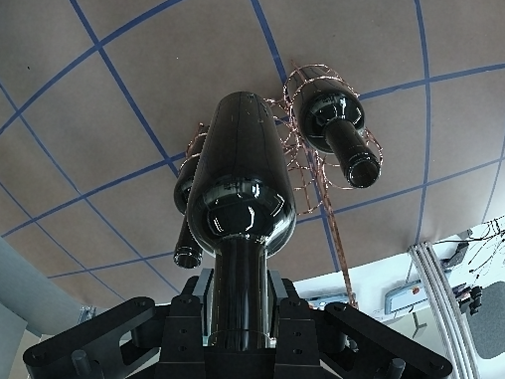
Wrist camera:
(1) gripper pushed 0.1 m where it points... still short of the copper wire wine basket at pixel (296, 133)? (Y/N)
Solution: Y.
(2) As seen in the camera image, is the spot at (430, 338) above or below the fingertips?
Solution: Below.
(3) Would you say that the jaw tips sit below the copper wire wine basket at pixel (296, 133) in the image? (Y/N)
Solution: Y.
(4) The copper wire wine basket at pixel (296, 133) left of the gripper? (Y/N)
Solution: N.
